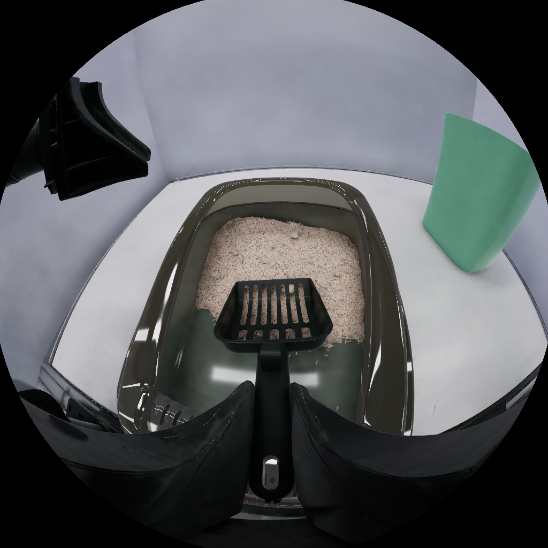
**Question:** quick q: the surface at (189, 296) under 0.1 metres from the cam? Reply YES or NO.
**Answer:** NO

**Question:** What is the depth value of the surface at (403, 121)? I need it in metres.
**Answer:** 0.402 metres

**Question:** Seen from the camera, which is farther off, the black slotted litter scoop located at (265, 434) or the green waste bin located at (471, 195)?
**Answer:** The green waste bin

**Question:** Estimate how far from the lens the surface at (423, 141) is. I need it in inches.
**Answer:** 17.0 inches

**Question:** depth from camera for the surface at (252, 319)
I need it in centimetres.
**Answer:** 22.9 centimetres

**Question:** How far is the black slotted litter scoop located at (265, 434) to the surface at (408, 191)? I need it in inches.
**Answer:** 26.1 inches

